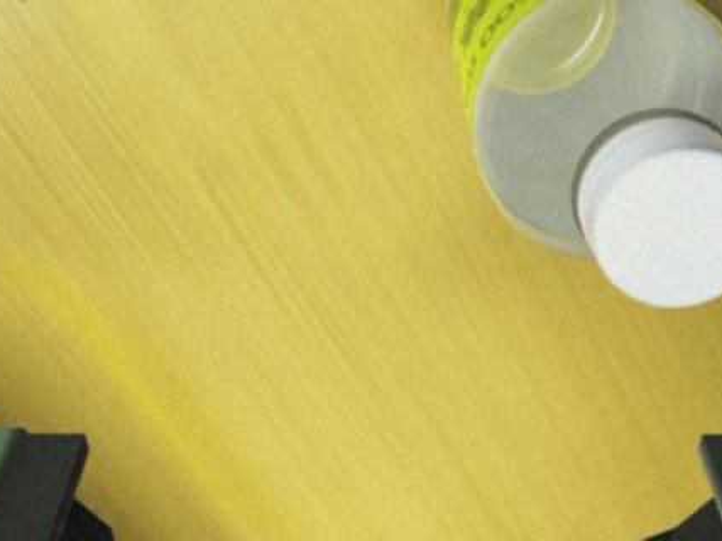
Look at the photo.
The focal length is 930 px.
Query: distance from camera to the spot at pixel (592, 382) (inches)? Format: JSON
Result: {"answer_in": 16.5}
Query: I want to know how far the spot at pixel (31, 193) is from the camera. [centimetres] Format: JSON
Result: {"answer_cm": 38.9}
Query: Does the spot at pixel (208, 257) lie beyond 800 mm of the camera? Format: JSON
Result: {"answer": false}
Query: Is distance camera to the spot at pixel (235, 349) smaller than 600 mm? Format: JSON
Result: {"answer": true}
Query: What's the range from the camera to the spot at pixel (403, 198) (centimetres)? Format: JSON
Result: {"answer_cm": 38.4}
